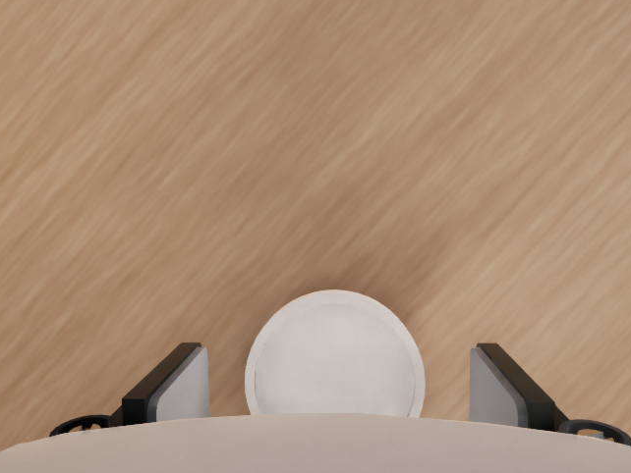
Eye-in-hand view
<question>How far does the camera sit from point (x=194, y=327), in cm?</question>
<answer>~20.2 cm.</answer>
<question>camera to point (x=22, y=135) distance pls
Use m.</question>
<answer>~0.206 m.</answer>
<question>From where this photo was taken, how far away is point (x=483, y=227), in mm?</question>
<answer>~195 mm.</answer>
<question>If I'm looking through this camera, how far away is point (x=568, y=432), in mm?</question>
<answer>~92 mm.</answer>
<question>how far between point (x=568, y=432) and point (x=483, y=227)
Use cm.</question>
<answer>~11.3 cm.</answer>
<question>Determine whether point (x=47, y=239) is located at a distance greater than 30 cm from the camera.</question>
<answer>No.</answer>
